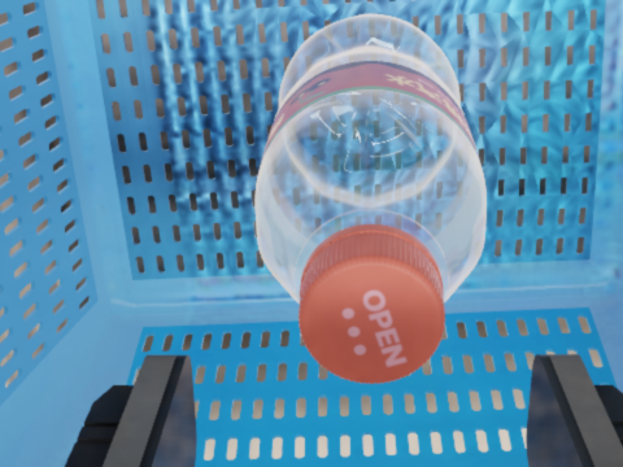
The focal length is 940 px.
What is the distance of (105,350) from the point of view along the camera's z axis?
355 millimetres

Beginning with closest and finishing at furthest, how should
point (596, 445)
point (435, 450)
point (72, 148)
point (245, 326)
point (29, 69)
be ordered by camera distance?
point (596, 445) → point (29, 69) → point (72, 148) → point (245, 326) → point (435, 450)

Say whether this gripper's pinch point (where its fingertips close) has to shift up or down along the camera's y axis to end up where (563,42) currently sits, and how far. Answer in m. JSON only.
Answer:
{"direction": "up", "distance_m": 0.095}

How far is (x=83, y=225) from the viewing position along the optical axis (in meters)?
0.349

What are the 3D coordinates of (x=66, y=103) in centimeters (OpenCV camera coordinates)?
(-8.5, -4.6, 33.3)

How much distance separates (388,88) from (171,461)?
115mm

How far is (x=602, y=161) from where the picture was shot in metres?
0.336

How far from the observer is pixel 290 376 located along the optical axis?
13.31 inches

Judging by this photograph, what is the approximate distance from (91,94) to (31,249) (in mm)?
61

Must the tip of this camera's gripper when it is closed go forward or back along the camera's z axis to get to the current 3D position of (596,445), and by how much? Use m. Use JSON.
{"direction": "back", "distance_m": 0.028}

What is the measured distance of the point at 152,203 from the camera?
357 millimetres

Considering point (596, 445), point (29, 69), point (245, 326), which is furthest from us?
point (245, 326)

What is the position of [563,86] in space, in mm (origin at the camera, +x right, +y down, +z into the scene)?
(88, -51, 326)

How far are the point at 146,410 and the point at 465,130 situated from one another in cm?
12.3

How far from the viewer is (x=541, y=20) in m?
0.317

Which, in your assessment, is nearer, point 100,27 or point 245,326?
point 100,27

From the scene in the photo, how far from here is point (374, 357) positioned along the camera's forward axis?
0.597 feet

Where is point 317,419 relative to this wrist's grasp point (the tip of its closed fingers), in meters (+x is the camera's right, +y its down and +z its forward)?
(-0.006, 0.034, 0.163)

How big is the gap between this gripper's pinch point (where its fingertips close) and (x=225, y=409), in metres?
0.177

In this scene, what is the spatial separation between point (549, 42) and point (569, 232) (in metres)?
0.072

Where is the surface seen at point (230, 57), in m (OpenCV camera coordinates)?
(-0.028, -0.061, 0.328)

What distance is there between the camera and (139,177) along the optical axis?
348 mm

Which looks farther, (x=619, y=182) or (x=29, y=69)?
(x=619, y=182)

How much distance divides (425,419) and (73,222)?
5.97 inches

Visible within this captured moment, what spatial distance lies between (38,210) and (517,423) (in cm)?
17.5

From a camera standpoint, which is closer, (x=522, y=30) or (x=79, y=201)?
(x=522, y=30)

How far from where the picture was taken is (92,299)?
0.358 metres
